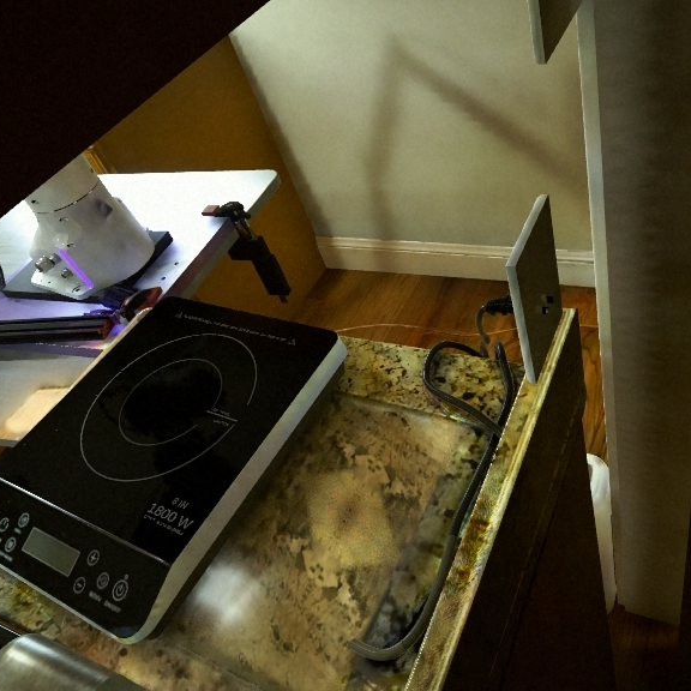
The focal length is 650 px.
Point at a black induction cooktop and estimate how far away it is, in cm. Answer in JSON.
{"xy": [223, 412], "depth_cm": 67.9}
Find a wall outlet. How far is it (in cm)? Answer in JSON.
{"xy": [526, 282], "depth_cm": 45.9}
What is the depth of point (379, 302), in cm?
228.9
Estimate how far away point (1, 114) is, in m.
0.130
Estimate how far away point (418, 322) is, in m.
2.173
